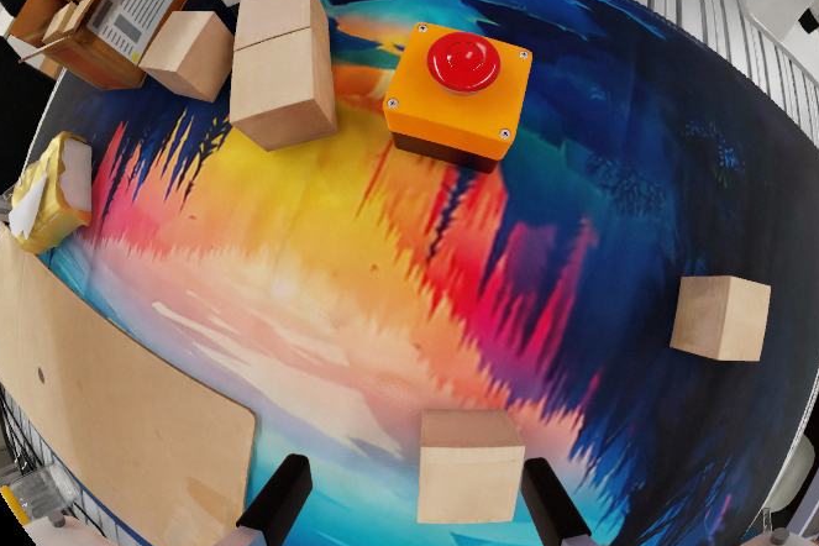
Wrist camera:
Projected onto the approach axis, the distance from the fingertips to the orange button box @ (x=467, y=77) comes to 33 mm.
The gripper-frame move from the fingertips to the brown cardboard box @ (x=134, y=16) is 288 mm left, 322 mm up and 62 mm forward.
The left/right displacement of the wooden block @ (x=470, y=465) relative to the tool tip is 28 mm right.
